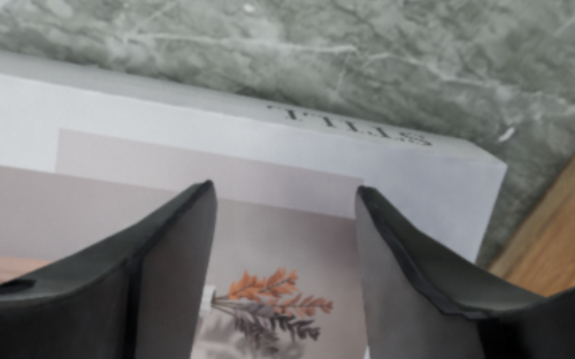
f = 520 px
<question>Looking at this photo, what's the depth of the point at (x=30, y=191)?
A. 9.2 cm B. 18.1 cm C. 4.7 cm</question>
<answer>B. 18.1 cm</answer>
<question>Looking at this photo, what's the depth of the point at (x=509, y=100)?
A. 23.0 cm B. 12.4 cm</question>
<answer>A. 23.0 cm</answer>
<question>Looking at this photo, what's the depth of the point at (x=175, y=123)?
A. 11.2 cm B. 17.9 cm</question>
<answer>B. 17.9 cm</answer>
<question>Looking at this photo, what's the depth of the point at (x=280, y=153)?
A. 124.4 cm B. 66.3 cm C. 18.8 cm D. 35.3 cm</question>
<answer>C. 18.8 cm</answer>
<question>Looking at this photo, what's the depth of the point at (x=534, y=101)?
A. 12.9 cm B. 4.0 cm C. 7.2 cm D. 23.2 cm</question>
<answer>D. 23.2 cm</answer>
